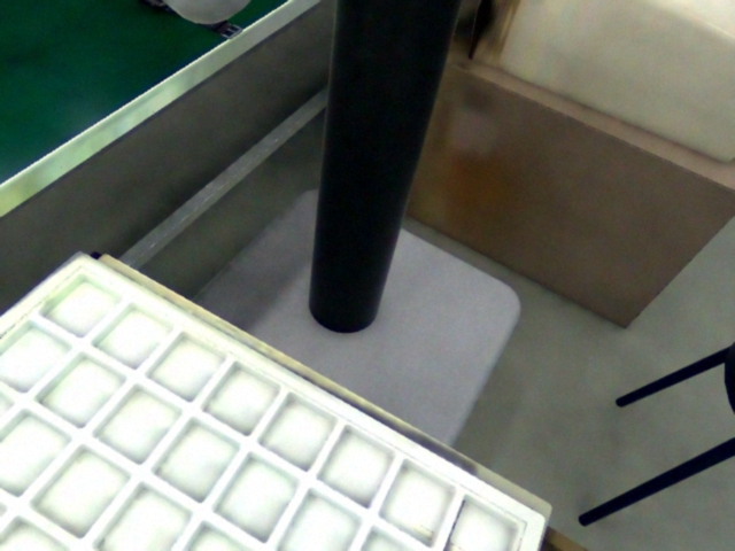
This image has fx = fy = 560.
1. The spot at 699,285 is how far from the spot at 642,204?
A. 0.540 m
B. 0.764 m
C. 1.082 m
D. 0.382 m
A
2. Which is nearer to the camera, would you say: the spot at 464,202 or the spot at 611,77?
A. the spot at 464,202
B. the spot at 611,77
B
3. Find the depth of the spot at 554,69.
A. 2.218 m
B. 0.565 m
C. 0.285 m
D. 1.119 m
D
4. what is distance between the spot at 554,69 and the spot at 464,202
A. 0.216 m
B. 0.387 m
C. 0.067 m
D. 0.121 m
B
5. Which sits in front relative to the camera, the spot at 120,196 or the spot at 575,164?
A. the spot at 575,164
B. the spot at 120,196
A
